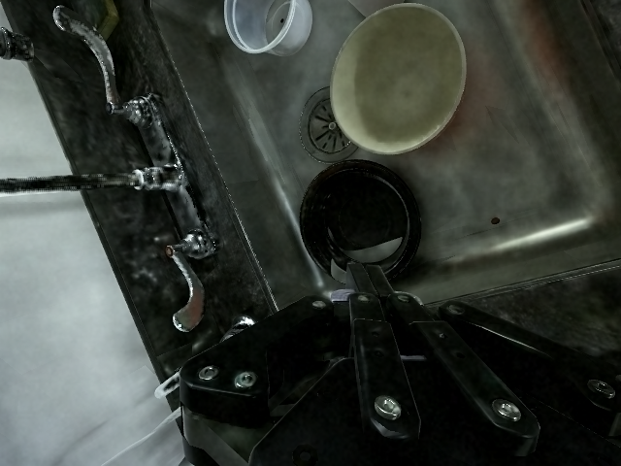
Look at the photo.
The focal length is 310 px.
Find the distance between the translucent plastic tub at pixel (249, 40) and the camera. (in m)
It's roughly 0.475 m from the lens.
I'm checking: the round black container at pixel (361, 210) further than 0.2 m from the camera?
Yep.
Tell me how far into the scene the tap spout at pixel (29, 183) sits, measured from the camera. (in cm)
30.2 cm from the camera.
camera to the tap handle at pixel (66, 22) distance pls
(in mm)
I'd estimate 354 mm.
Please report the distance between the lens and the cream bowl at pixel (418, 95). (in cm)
Depth: 39.3 cm.
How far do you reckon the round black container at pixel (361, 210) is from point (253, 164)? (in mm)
approx 190 mm
